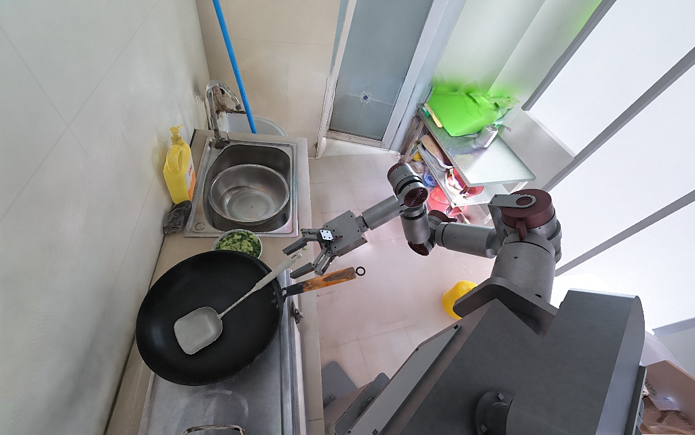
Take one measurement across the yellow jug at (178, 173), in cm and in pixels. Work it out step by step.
True size ~ 21.1 cm
Edge pixels: (173, 144), (184, 200)
Size in the image = sqrt((184 - 173)**2 + (200 - 144)**2) = 57 px
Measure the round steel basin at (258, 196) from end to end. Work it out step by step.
True size ~ 34.0 cm
Edge pixels: (207, 195), (288, 195)
Size in the image = 288 - 207 = 81 px
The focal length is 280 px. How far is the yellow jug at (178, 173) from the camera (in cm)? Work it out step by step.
Distance = focal length * true size / size in the image = 280 * 21.1 / 57 = 103.6 cm
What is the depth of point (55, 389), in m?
0.52
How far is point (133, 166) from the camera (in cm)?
78.4
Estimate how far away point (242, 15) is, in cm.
142.7
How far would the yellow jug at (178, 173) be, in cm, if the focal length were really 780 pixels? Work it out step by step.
Distance = focal length * true size / size in the image = 780 * 21.1 / 57 = 288.7 cm
